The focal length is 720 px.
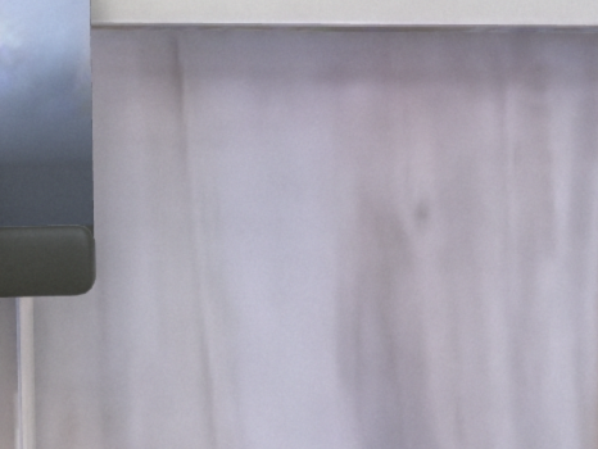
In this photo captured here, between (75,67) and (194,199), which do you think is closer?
(75,67)

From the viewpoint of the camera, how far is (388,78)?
22.5 cm

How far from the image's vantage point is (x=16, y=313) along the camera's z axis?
0.219 meters

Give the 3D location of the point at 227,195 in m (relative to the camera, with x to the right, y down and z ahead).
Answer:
(-0.023, -0.009, 0.229)

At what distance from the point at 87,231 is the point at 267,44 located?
8.0 cm

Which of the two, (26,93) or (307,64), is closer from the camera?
(26,93)

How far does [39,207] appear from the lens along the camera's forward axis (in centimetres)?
19.7

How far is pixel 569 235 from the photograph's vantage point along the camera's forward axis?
23.5 centimetres

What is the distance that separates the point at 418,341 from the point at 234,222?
2.79 inches

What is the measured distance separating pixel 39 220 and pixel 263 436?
0.104 metres

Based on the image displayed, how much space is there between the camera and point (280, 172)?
0.750ft

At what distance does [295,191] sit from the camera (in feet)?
0.753

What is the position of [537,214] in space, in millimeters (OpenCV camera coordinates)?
(74, -3, 234)

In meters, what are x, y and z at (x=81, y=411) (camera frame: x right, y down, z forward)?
(-0.073, 0.063, 0.238)

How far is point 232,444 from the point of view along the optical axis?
24.2cm

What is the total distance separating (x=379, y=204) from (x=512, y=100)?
0.051 meters

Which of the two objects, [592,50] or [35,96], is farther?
[592,50]

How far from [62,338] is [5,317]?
0.022 metres

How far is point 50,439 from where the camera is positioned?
23.9 cm

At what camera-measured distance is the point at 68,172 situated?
0.197m

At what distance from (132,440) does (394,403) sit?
88mm
